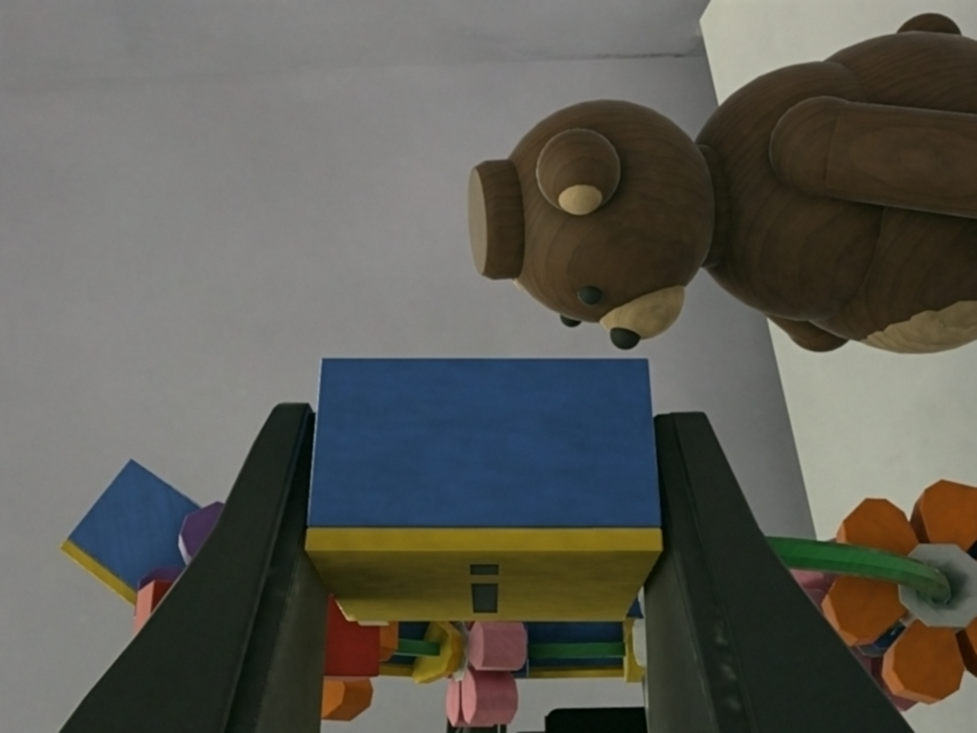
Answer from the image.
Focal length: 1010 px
(1) Give the distance from the end effector fingertips to the bear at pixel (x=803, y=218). [metres] Digits only.
Solution: 0.191
